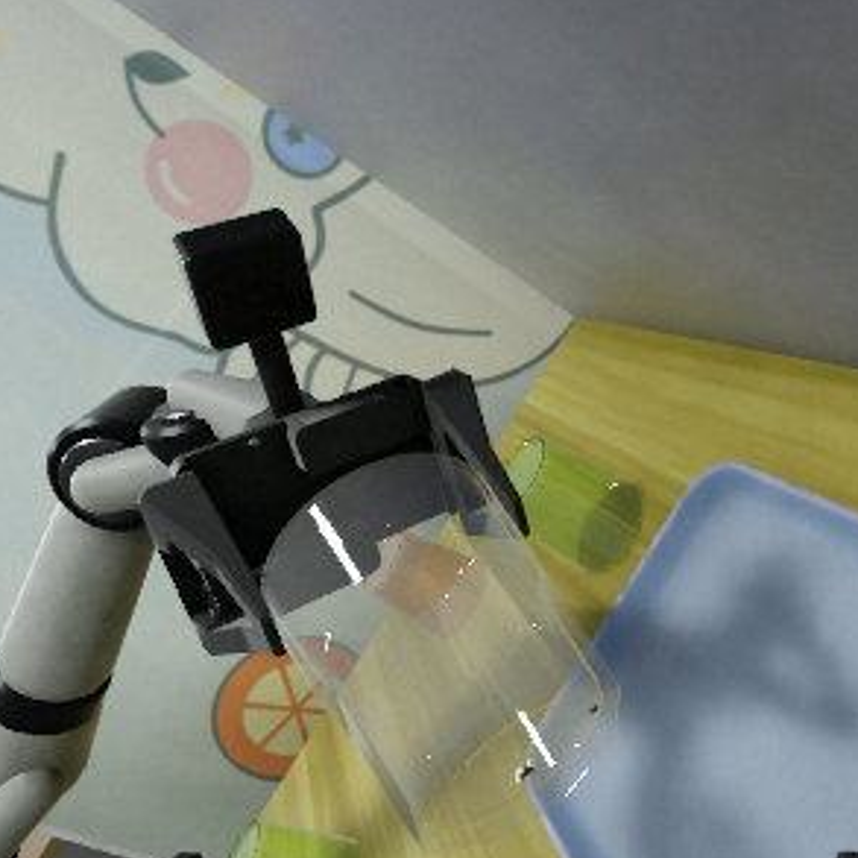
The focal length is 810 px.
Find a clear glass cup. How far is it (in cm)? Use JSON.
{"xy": [510, 718], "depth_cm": 19.2}
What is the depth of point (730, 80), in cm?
24.1
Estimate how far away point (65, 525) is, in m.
0.422
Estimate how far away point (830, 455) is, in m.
0.418
